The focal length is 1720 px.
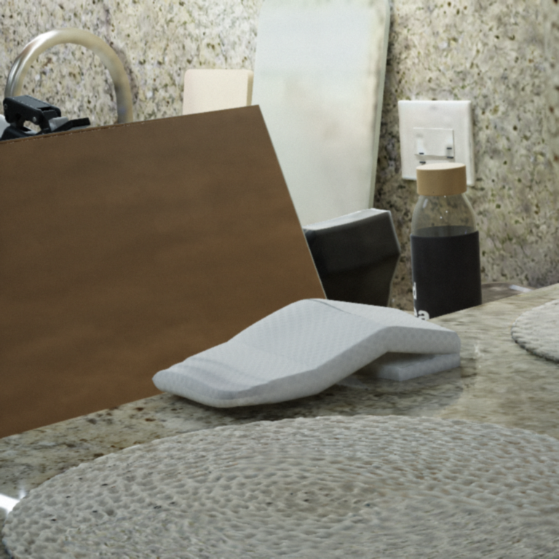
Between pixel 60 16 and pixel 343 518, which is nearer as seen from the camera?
pixel 343 518

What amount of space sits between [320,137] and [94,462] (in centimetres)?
106.3

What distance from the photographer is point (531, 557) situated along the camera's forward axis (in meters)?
0.95

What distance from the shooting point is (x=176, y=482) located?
112.8 centimetres

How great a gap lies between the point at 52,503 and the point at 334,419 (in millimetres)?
240

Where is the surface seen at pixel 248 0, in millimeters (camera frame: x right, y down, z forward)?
(-41, -374, 2307)

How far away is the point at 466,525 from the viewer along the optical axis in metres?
1.01

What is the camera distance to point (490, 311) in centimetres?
160.3

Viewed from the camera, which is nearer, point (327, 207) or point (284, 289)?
point (284, 289)

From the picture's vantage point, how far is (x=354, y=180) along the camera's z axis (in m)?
2.15

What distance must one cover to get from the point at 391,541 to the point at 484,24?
112.9 centimetres

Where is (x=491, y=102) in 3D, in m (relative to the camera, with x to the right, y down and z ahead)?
(0.249, -0.207, 2.023)

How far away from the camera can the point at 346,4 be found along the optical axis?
2.15 metres

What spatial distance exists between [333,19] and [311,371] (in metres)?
0.95

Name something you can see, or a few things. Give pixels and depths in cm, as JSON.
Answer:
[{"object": "white towel", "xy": [234, 368], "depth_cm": 133.0}]

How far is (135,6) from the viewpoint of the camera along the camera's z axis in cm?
249.0

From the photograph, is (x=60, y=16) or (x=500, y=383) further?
(x=60, y=16)

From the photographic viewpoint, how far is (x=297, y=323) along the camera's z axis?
4.564 feet
